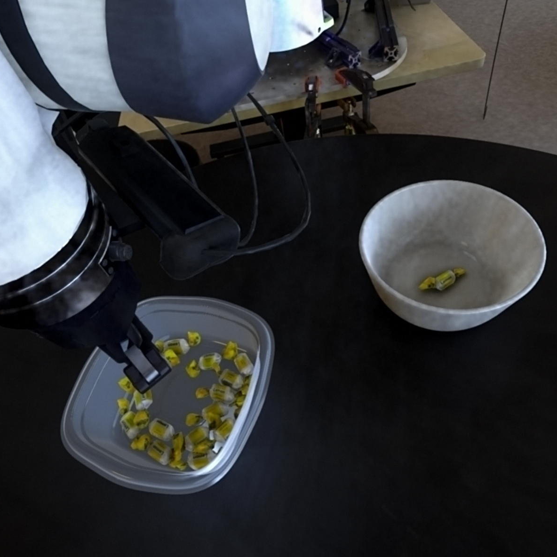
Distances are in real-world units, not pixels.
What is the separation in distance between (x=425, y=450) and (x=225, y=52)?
32.7cm

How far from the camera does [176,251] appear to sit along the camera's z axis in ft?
0.76

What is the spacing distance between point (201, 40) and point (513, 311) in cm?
38.0

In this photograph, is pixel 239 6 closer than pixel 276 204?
Yes

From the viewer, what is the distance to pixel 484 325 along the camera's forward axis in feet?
1.30

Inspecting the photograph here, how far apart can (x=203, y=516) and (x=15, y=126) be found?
31.7 cm

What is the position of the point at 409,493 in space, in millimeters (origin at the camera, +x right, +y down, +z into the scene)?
(104, 171, 322)

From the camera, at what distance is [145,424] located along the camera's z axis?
1.246 ft

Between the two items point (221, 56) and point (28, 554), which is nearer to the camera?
point (221, 56)

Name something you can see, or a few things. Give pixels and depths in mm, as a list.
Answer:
- bowl [457,218]: 434 mm
- sweet [193,370]: 402 mm

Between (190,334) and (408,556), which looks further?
(190,334)

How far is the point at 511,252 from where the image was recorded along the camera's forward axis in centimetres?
39.3

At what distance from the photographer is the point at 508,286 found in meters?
0.39

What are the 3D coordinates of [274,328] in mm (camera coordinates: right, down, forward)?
(-5, 53, 435)

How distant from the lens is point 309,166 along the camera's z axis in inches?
23.18

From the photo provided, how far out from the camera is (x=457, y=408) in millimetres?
354

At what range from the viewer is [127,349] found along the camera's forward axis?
0.948 ft

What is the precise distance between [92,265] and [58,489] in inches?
10.85
